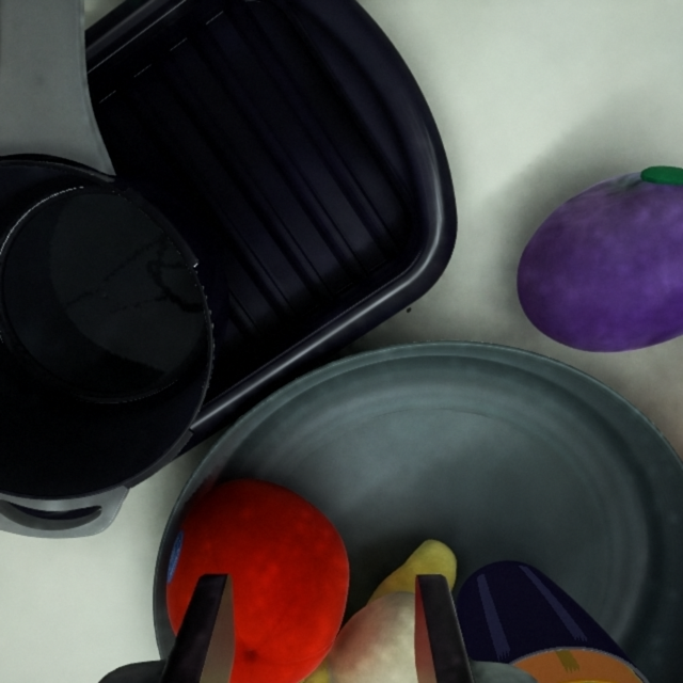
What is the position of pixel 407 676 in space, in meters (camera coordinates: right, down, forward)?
(0.026, 0.130, 0.270)

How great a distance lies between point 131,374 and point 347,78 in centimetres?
15.7

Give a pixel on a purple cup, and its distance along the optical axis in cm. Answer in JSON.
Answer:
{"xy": [497, 622], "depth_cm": 28.2}

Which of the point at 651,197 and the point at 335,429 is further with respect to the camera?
the point at 335,429

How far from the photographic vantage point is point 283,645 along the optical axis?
10.14 inches

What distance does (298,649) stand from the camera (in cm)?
26.2

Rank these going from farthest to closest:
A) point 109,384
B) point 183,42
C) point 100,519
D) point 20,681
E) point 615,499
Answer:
point 20,681 > point 615,499 > point 109,384 > point 183,42 > point 100,519

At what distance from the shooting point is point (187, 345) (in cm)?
30.8

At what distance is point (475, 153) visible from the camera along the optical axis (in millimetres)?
298

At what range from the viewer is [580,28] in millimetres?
287

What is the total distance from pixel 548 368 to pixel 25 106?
21.5cm

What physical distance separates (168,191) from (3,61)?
91 millimetres

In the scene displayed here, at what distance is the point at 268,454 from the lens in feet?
1.050

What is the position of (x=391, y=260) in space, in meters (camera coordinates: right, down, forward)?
(0.022, -0.035, 0.303)

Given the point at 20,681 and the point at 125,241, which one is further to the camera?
the point at 20,681

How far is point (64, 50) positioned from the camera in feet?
0.689

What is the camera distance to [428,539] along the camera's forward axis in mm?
335

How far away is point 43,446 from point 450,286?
0.600ft
